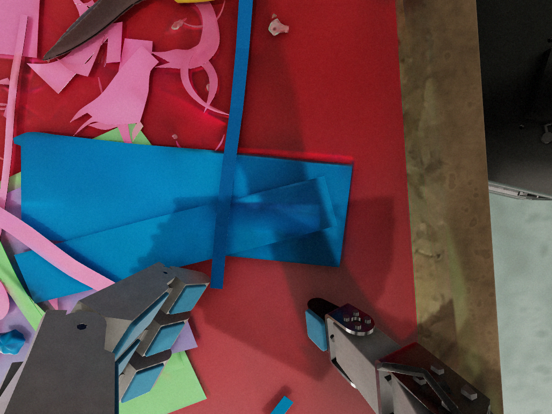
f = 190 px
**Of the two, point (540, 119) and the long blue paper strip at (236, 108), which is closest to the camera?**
The long blue paper strip at (236, 108).

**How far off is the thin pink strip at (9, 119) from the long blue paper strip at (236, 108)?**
18.1 cm.

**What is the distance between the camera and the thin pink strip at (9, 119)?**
15.0 cm.

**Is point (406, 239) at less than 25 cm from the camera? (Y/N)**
Y.

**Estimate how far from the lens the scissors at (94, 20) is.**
14.0 cm.

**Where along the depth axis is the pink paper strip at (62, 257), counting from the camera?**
14.9 cm.

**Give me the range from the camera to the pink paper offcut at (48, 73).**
15.0 cm.

